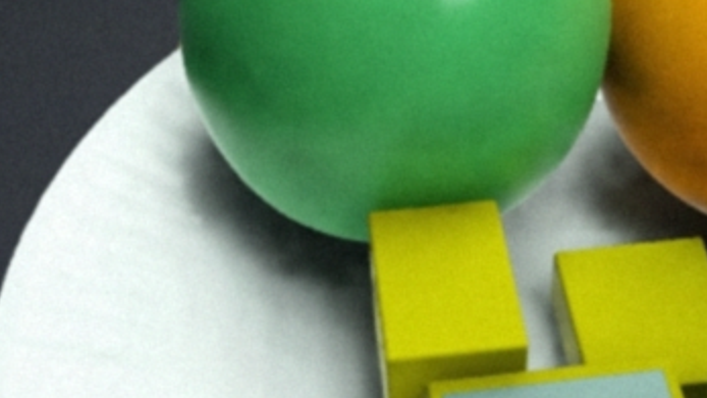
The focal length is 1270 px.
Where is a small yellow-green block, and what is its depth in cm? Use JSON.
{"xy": [428, 292], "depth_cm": 19.9}
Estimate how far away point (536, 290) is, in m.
0.240
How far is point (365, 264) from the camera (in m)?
0.246
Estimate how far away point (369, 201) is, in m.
0.210
